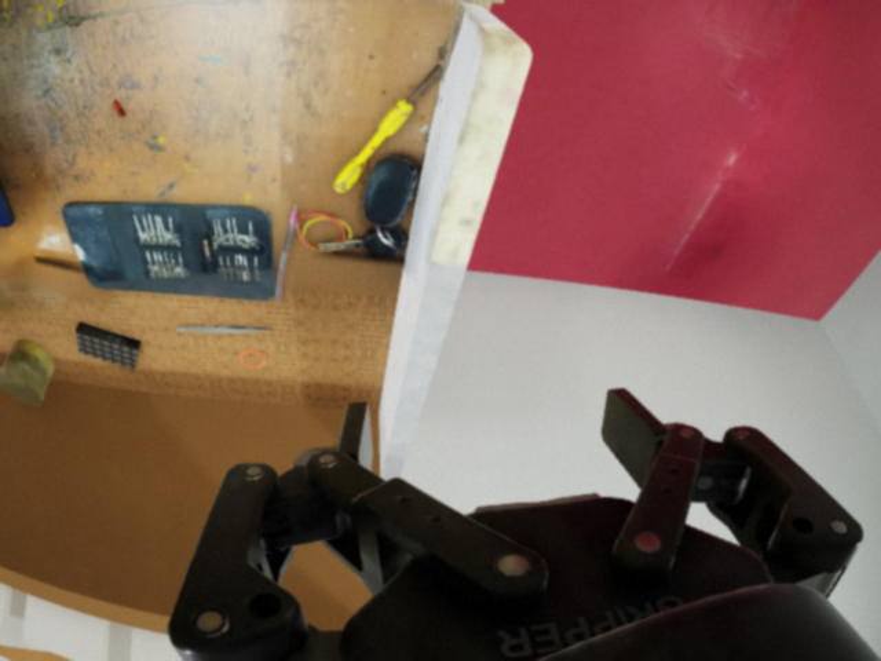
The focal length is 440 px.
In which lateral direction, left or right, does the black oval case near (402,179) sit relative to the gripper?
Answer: Left.
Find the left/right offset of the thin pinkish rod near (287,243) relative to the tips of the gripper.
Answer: 13.4 centimeters left.
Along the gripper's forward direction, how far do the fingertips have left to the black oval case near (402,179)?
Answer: 17.9 centimeters.
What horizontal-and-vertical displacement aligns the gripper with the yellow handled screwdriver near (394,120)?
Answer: 3.8 centimeters left, then 13.7 centimeters up.
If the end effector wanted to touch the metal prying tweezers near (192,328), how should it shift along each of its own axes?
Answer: 27.1 centimeters left, then 4.0 centimeters down, then 28.1 centimeters forward.
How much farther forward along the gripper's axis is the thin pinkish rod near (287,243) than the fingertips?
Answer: 22.1 centimeters.
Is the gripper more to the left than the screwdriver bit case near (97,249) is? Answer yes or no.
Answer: No.
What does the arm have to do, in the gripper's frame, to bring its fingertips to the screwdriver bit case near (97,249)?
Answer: 33.7 centimeters left, then 6.0 centimeters up, then 21.0 centimeters forward.
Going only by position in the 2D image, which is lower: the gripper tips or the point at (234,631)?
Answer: The point at (234,631).
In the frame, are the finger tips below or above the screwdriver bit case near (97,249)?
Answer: Below.
